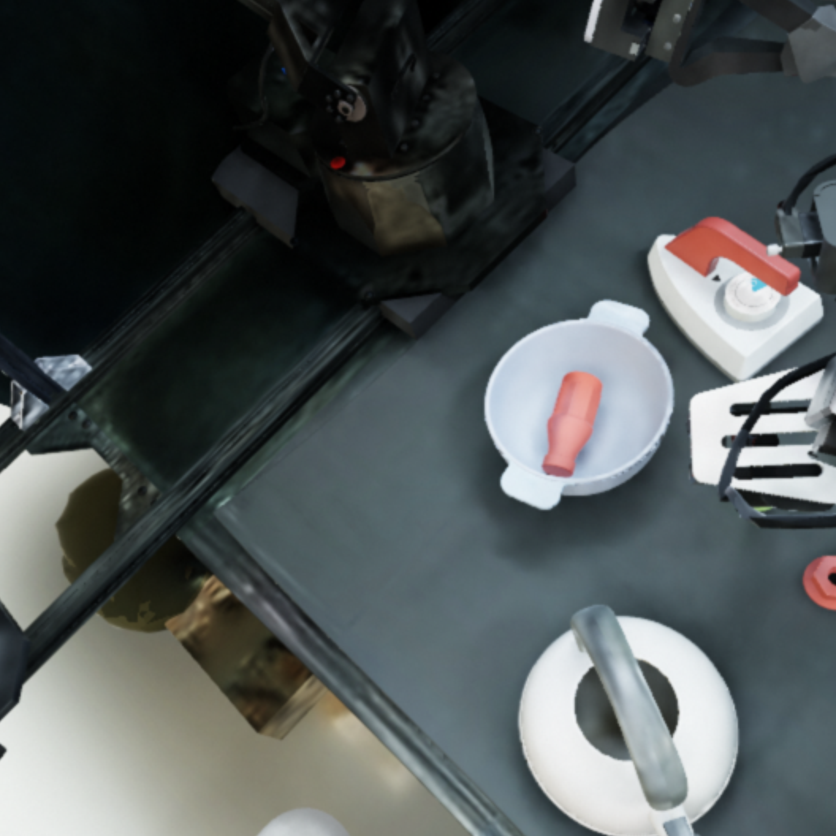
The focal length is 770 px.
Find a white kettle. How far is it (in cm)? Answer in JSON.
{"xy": [616, 735], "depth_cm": 45.7}
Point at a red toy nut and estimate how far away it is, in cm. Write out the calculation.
Position in the image: (819, 586)
Edges: (834, 555), (834, 609)
Apparent size = 609 − 555 = 54 px
True size ≈ 3.2 cm
Distance from the camera = focal length × true size ÷ apparent size = 770 × 3.2 ÷ 54 = 45.6 cm
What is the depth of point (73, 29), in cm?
52.1
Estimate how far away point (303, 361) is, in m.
0.597
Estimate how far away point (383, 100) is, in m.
0.505
